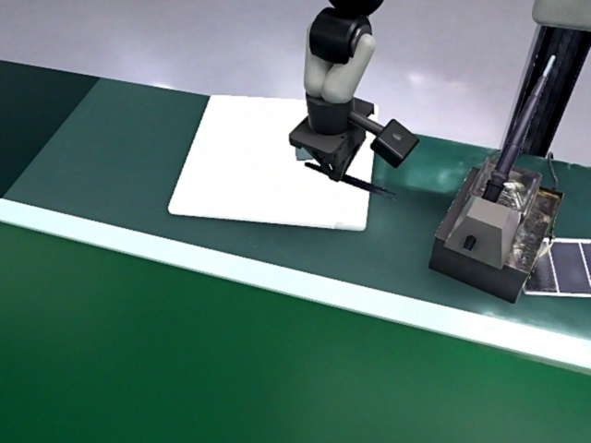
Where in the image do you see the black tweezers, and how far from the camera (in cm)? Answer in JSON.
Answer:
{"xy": [346, 180], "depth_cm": 75.4}

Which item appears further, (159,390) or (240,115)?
(240,115)

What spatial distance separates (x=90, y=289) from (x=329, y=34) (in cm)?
47.6

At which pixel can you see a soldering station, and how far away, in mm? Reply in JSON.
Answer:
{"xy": [514, 280], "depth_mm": 691}

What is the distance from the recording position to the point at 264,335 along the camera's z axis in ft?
2.40

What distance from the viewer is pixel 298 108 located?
0.97 metres

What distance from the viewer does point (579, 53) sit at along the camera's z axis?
1116mm

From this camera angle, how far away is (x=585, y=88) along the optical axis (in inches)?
82.44

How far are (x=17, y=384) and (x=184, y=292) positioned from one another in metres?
0.23

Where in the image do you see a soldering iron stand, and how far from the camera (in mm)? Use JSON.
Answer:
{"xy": [478, 222], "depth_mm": 648}

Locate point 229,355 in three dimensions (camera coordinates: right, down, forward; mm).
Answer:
(-84, 170, 717)

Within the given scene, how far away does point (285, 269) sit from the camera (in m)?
0.78

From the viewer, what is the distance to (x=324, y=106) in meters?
0.64

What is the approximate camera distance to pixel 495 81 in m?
2.15

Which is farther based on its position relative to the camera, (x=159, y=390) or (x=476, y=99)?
(x=476, y=99)

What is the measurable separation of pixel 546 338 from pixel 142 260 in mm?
550

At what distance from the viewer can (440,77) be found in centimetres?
218.7

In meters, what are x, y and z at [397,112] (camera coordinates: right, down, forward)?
(0.376, -0.403, 2.081)

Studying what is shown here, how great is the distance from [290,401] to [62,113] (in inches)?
26.73

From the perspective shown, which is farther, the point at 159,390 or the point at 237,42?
the point at 237,42
